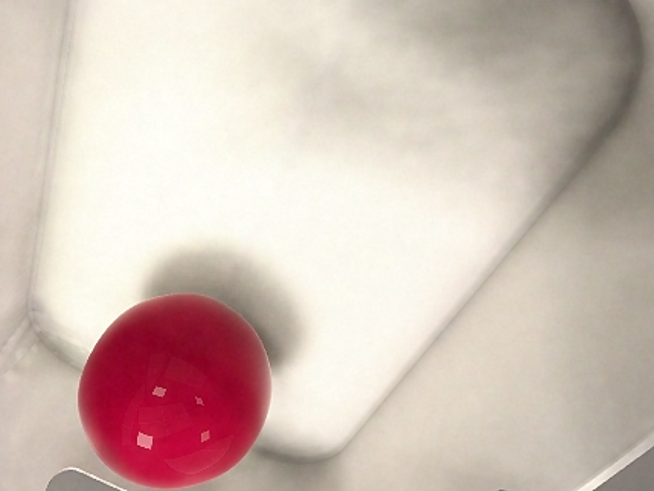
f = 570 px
The camera sees the point at (208, 285) at a depth of 24.8 centimeters.
The camera sees the red pomegranate seen at (144, 383) at a depth of 19.5 centimeters.
The camera sees the point at (137, 148) at a depth of 21.7 centimeters.
